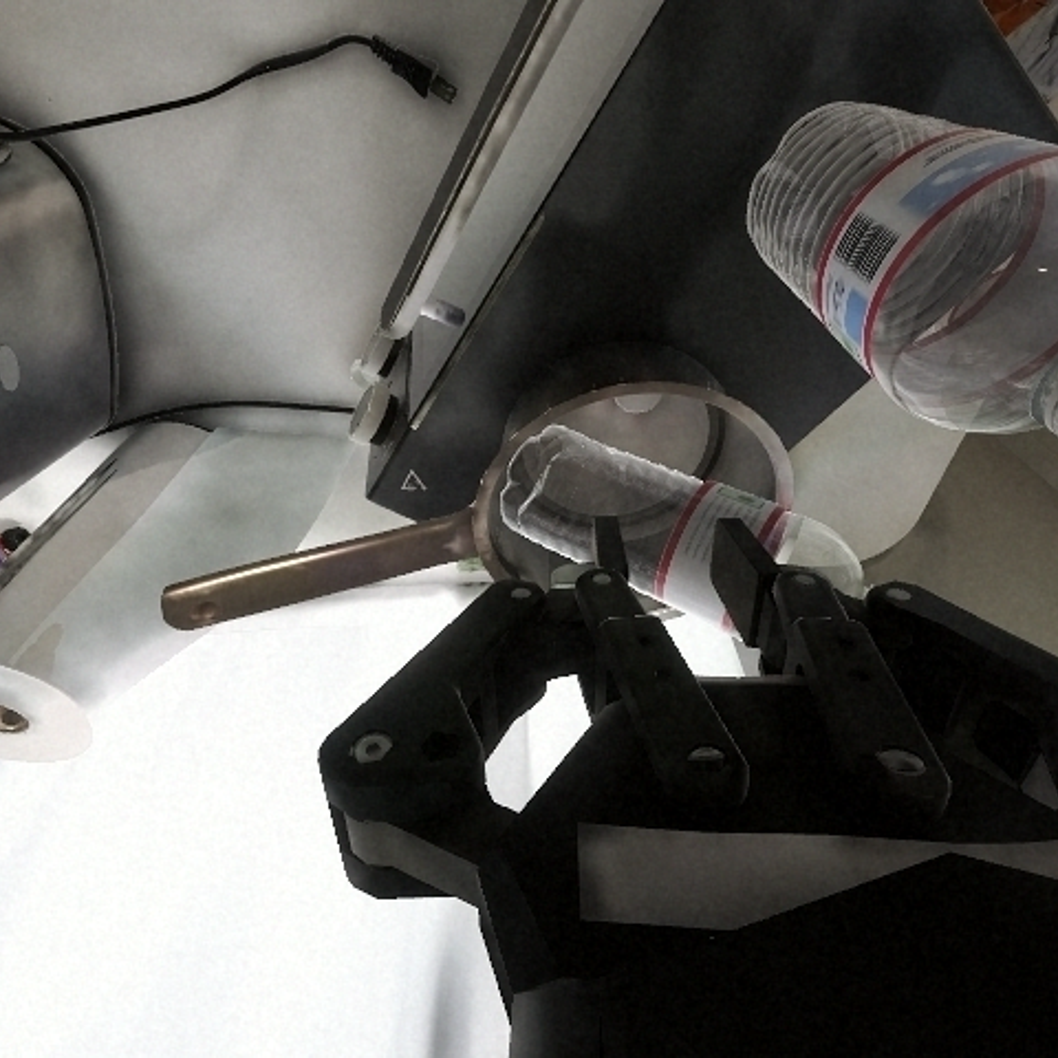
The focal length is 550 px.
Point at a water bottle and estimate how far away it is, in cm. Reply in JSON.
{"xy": [913, 221], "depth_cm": 13.9}
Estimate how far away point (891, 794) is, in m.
0.069
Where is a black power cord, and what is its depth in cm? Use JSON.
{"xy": [415, 65], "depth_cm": 34.9}
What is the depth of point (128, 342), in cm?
48.1
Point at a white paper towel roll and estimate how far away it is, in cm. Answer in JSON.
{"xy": [73, 673], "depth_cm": 35.6}
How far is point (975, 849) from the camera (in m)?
0.065
